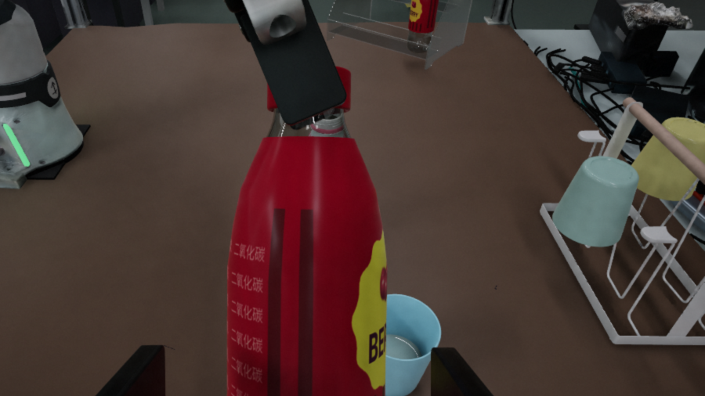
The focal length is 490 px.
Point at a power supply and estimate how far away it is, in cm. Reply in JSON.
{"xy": [670, 59], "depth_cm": 107.5}
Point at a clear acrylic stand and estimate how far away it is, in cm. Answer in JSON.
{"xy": [352, 12], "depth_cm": 129.2}
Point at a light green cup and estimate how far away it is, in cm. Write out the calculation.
Pixel: (586, 220)
Edge pixels: (581, 243), (609, 157)
Span in the image = sqrt((609 - 581)^2 + (243 - 157)^2) = 90 px
Actual span ≈ 10.3 cm
Depth = focal length * actual span / span in the image = 490 * 10.3 / 90 = 56.1 cm
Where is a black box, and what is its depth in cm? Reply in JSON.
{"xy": [627, 23], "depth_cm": 102.9}
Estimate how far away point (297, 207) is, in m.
0.155
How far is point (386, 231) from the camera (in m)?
0.700
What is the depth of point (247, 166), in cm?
82.5
